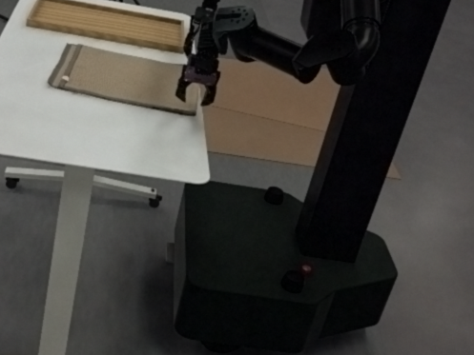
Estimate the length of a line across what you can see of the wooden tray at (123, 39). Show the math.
Real span ~ 49.1 cm
Edges: (26, 22), (182, 50)
Span in the image = sqrt((182 - 26)**2 + (50 - 22)**2) = 158 px
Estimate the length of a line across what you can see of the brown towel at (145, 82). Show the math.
Real span ~ 40.7 cm
Edges: (57, 64), (198, 93)
Span in the image = sqrt((198 - 57)**2 + (93 - 64)**2) = 144 px
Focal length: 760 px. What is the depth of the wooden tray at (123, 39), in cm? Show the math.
Distance = focal length * real span / span in the image = 760 * 49.1 / 158 = 236.2 cm
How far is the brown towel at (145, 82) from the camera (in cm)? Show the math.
Distance = focal length * real span / span in the image = 760 * 40.7 / 144 = 214.8 cm
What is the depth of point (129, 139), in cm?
184.9
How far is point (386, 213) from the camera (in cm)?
334.5
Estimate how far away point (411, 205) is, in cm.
345.3
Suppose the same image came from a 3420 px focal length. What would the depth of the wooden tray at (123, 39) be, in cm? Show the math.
Distance = focal length * real span / span in the image = 3420 * 49.1 / 158 = 1062.8 cm
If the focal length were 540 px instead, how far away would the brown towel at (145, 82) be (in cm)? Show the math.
Distance = focal length * real span / span in the image = 540 * 40.7 / 144 = 152.6 cm
